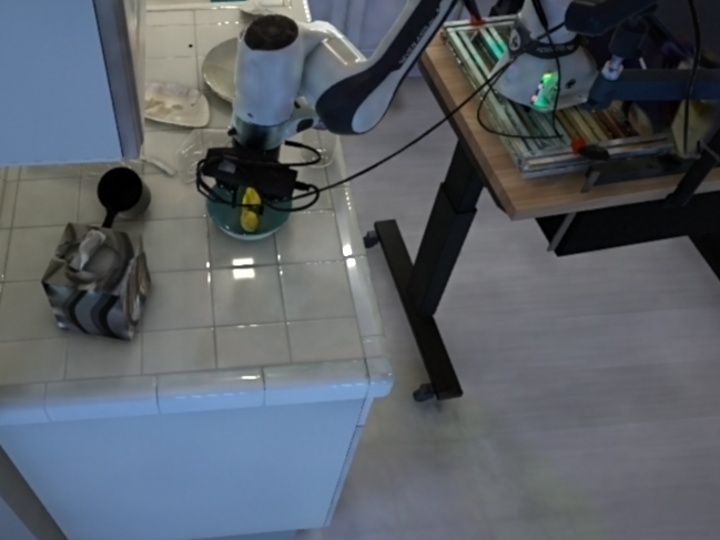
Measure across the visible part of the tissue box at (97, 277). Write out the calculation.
Real size: about 16.6 cm
Edge pixels: (87, 333), (106, 228)
Size in the image = sqrt((106 - 87)^2 + (333 - 228)^2) = 107 px
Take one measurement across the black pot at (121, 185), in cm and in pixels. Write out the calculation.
Real size: about 8.7 cm
Edge pixels: (98, 199), (150, 193)
Size in the image = sqrt((150 - 98)^2 + (199 - 193)^2) = 52 px
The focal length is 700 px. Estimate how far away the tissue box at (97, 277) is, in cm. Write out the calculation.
Distance from the camera = focal length * real size / size in the image = 700 * 16.6 / 107 = 108.6 cm
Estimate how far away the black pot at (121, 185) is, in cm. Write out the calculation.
Distance from the camera = focal length * real size / size in the image = 700 * 8.7 / 52 = 117.1 cm
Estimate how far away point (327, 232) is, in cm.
120.2
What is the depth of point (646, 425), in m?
1.98
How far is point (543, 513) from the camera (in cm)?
182.1
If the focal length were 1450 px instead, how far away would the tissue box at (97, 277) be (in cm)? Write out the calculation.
Distance from the camera = focal length * real size / size in the image = 1450 * 16.6 / 107 = 225.0 cm
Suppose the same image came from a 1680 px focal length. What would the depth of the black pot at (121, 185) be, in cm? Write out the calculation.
Distance from the camera = focal length * real size / size in the image = 1680 * 8.7 / 52 = 281.1 cm
